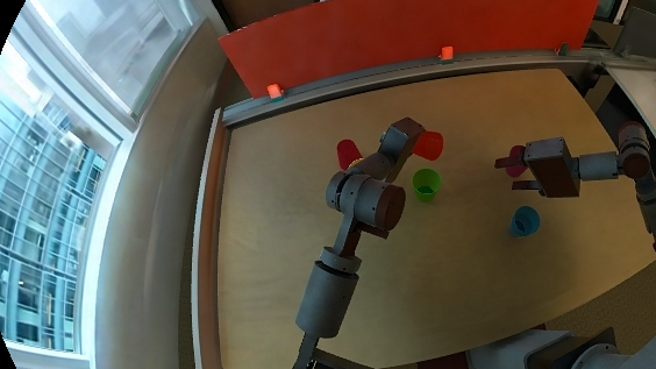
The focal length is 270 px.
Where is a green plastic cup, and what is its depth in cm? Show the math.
Location: (422, 190)
Edges: (426, 169), (426, 202)
Apparent size = 202 − 169 = 33 px
Actual size ≈ 9.0 cm
Depth = focal length × actual size / apparent size = 270 × 9.0 / 33 = 73.6 cm
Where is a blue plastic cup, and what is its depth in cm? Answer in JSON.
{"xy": [528, 218], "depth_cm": 62.7}
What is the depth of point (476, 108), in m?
0.860
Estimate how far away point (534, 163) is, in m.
0.441
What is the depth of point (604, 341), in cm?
27.9
